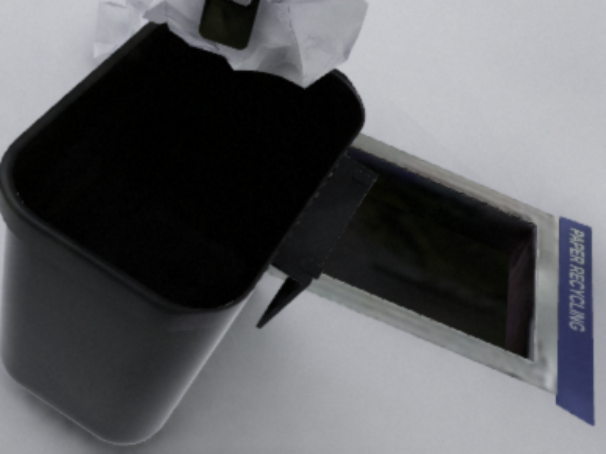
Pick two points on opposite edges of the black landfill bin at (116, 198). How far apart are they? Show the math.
Physical size: about 14.4 cm
Edge pixels: (58, 100), (269, 322)
Size in pixels = sqrt((269 - 58)^2 + (322 - 100)^2) = 306 px
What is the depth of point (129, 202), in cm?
59.8
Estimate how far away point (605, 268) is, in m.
0.70
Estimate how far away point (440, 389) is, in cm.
58.8
